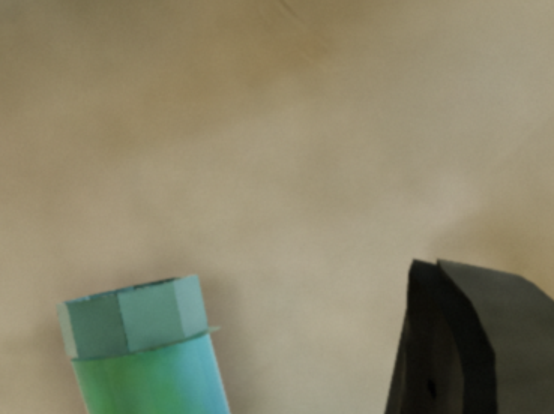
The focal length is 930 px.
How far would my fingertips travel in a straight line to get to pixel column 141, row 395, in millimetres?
Pixel column 141, row 395 is 39 millimetres away.
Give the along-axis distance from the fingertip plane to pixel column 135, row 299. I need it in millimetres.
Approx. 32 millimetres.
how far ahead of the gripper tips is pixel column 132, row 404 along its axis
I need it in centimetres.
Something like 2.1 centimetres.
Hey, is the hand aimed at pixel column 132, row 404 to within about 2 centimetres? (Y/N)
N
